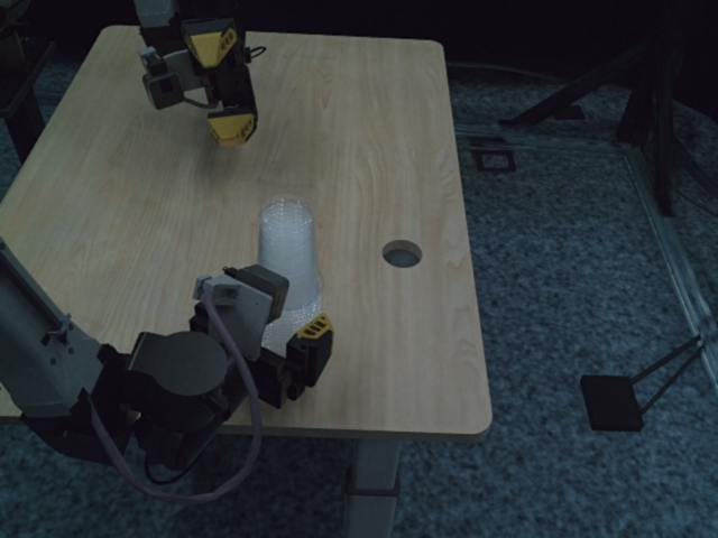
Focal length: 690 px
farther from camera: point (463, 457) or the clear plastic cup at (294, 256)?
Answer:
Point (463, 457)
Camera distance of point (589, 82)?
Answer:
1.93 m
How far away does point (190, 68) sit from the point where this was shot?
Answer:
0.88 m
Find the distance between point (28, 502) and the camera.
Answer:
1.23 m
